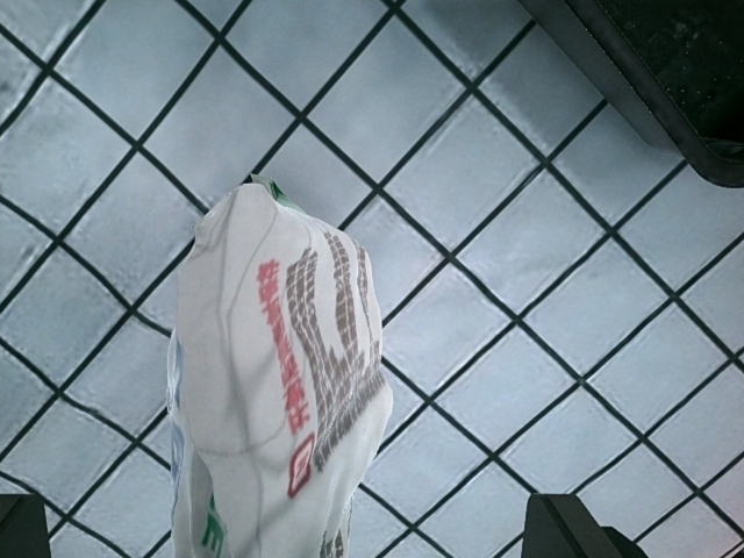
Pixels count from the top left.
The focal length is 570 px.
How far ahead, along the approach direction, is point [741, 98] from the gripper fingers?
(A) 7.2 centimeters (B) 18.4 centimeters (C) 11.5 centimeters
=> C
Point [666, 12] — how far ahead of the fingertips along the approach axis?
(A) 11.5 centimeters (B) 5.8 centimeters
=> A
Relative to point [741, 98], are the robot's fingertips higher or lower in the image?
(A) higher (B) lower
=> B
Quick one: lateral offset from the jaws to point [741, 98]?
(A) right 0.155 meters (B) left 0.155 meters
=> A
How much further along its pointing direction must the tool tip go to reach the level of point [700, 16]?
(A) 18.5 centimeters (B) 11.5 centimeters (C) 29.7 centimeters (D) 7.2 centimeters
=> B
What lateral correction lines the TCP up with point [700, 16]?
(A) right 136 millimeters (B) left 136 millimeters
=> A
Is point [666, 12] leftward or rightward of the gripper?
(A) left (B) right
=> B
